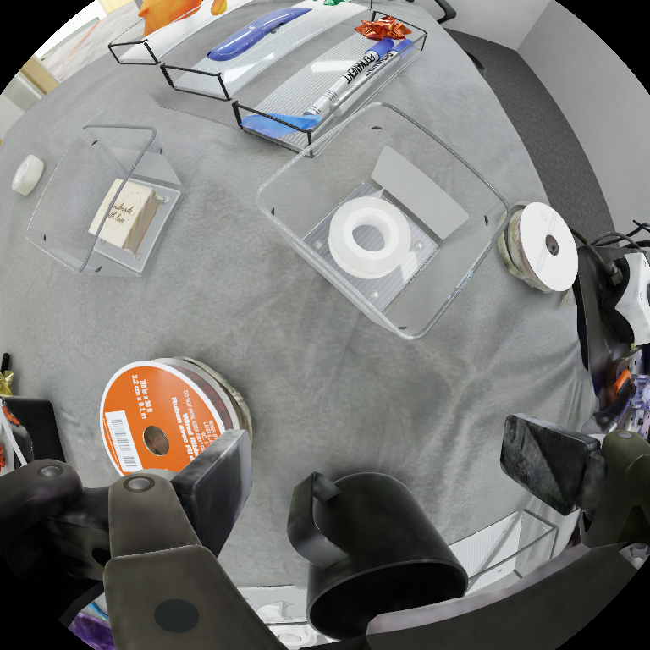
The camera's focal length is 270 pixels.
Pixel (442, 64) and the clear bin at (66, 217) differ in depth, and the closer of them is the clear bin at (66, 217).
Measured from the camera, the tape roll at (389, 216) is 17 centimetres away.
The marker at (370, 56) appears at a camera distance of 18 centimetres.
In this image, the depth of the ribbon roll at (529, 227) is roughly 18 centimetres.
